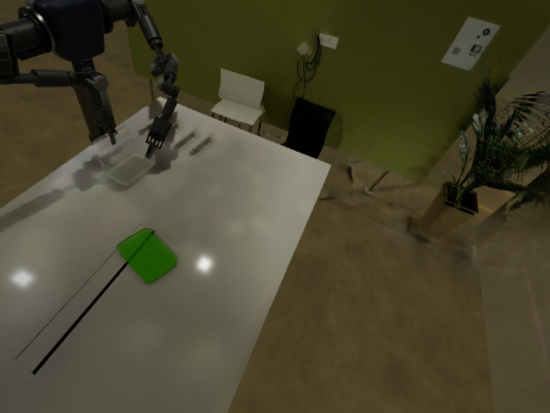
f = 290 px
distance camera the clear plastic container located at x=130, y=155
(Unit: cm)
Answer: About 153 cm.
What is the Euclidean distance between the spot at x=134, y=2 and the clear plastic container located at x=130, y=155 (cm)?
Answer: About 81 cm.
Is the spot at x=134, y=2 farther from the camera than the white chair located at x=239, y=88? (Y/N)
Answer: N.
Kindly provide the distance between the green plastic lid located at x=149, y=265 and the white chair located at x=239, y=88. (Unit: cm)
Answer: About 217 cm.
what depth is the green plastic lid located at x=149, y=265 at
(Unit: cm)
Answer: About 117 cm.
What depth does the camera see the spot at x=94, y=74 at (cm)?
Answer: About 114 cm.
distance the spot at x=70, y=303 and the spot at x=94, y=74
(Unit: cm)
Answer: About 88 cm.
